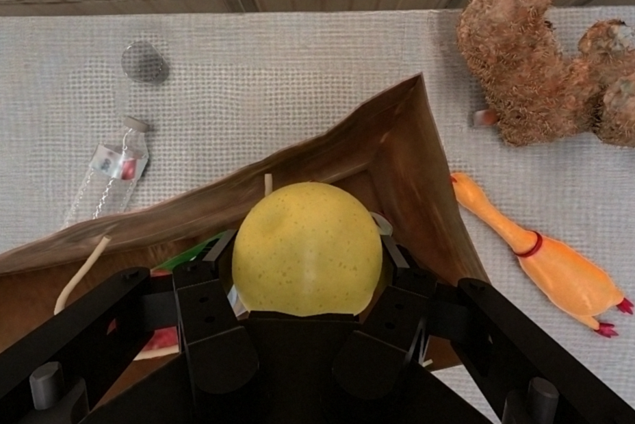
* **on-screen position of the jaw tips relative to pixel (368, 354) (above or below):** above
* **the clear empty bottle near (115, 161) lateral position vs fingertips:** left 25.9 cm
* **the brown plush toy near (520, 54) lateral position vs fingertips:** right 21.2 cm
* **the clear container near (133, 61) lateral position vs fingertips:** left 26.1 cm
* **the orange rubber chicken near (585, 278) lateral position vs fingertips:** right 33.7 cm
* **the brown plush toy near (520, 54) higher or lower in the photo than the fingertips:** higher
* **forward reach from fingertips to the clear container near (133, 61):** 28.9 cm
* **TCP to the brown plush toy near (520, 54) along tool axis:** 16.4 cm
